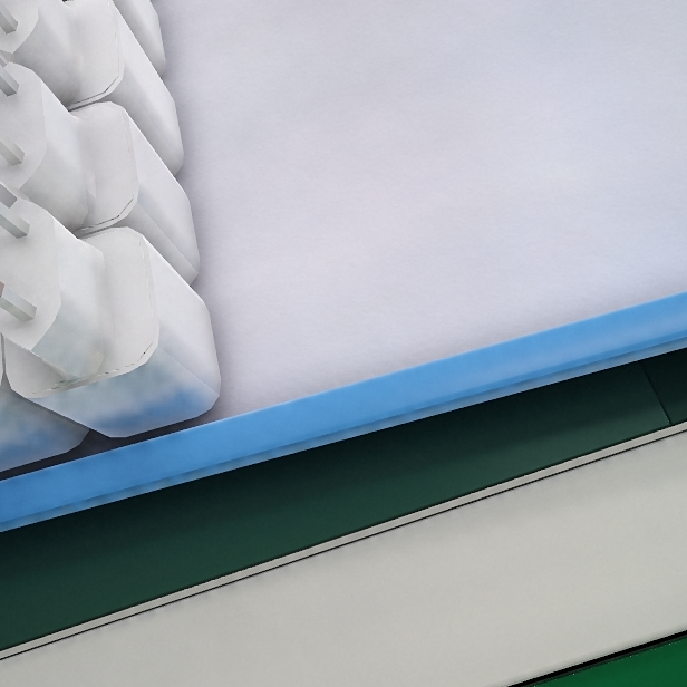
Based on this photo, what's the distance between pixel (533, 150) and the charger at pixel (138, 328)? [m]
approximately 0.114 m
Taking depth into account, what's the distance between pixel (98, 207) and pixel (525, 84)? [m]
approximately 0.121 m
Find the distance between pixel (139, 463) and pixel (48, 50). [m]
approximately 0.097 m
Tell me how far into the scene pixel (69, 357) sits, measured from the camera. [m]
approximately 0.146 m
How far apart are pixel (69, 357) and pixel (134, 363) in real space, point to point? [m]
approximately 0.013 m
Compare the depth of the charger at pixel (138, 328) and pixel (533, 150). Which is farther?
pixel (533, 150)
